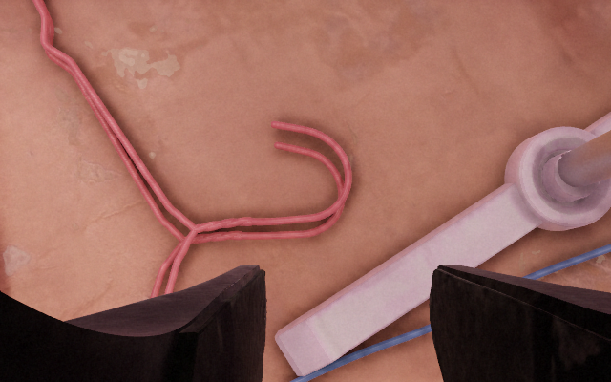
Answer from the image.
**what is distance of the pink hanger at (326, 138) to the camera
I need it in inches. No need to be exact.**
around 13 inches

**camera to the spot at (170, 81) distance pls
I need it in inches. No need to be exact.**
around 14 inches

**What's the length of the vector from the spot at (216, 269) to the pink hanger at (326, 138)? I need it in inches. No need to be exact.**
around 4 inches

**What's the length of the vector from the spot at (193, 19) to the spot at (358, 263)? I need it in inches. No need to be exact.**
around 7 inches

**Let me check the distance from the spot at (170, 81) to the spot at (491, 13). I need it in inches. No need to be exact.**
around 8 inches

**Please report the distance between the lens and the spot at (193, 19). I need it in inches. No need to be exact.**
around 14 inches

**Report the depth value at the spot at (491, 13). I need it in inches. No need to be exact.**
around 14 inches

